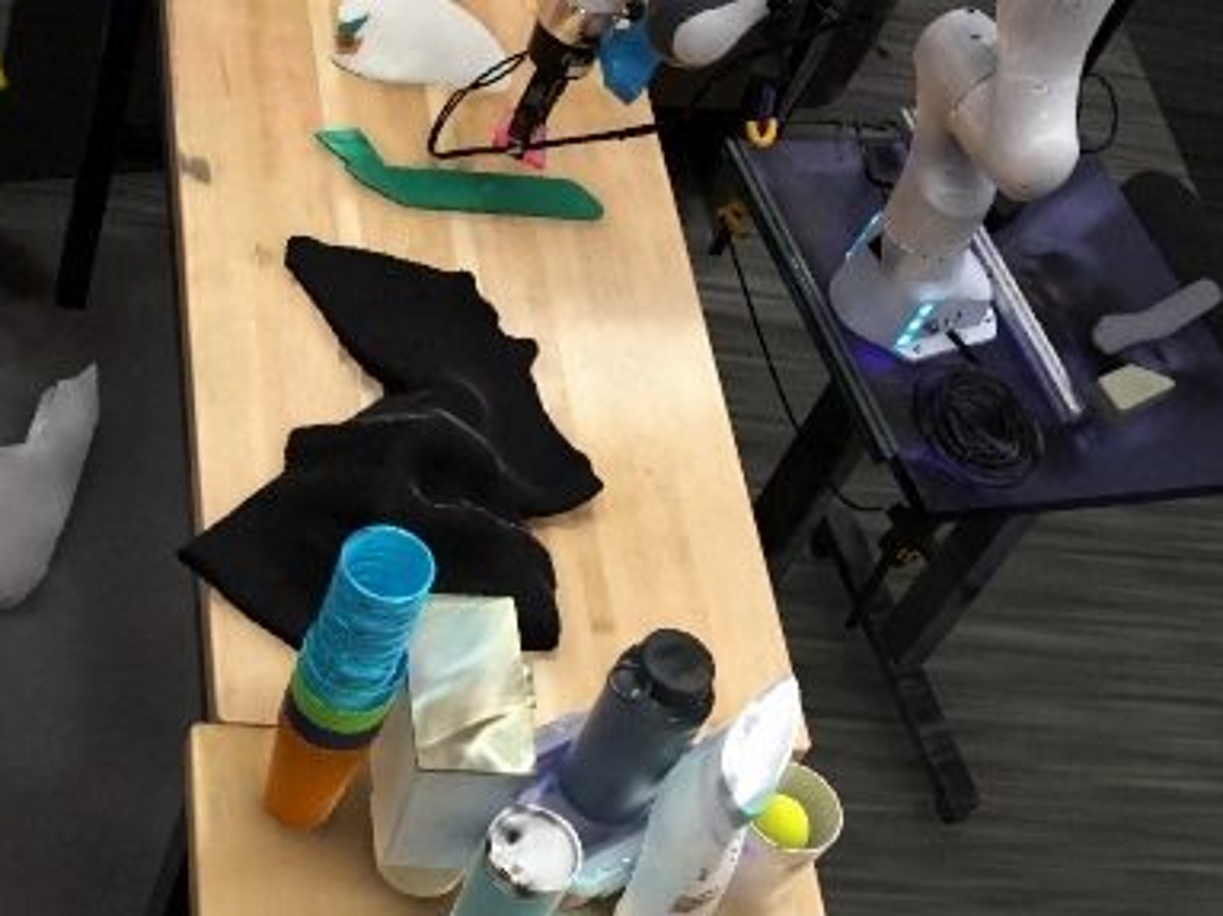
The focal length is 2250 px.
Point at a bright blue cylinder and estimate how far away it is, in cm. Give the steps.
Location: (394, 572)
Edges: (343, 688), (399, 530)
Apparent size = sqrt((399 - 343)^2 + (688 - 530)^2) = 168 px
Actual size ≈ 14.1 cm
Distance from the camera = focal length * actual size / apparent size = 2250 * 14.1 / 168 = 188.8 cm
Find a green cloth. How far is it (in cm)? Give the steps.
Location: (356, 148)
Edges: (338, 157), (598, 220)
Apparent size = sqrt((598 - 338)^2 + (220 - 157)^2) = 268 px
Actual size ≈ 31.0 cm
Distance from the camera = focal length * actual size / apparent size = 2250 * 31.0 / 268 = 260.3 cm
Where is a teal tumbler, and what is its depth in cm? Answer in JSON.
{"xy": [509, 863], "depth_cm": 183.3}
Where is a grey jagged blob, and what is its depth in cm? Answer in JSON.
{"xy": [27, 493], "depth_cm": 336.5}
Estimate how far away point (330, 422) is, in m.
2.31
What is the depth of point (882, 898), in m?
3.43
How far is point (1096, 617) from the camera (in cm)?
392.7
